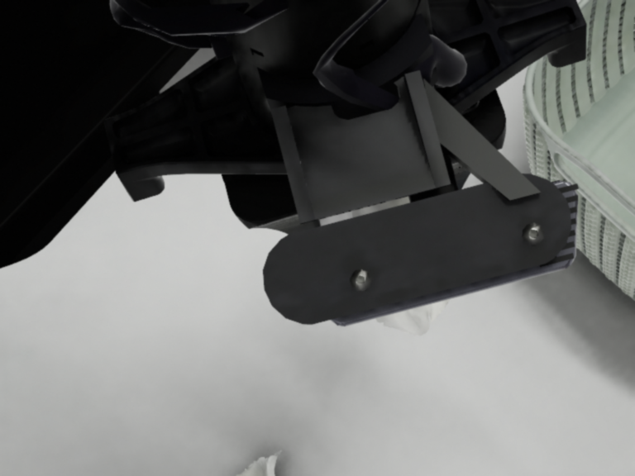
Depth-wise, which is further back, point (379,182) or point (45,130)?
point (45,130)
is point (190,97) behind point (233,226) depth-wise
No
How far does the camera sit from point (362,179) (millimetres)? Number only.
372
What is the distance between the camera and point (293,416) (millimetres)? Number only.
634
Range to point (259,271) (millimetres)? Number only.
665
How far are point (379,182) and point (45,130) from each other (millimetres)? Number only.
947
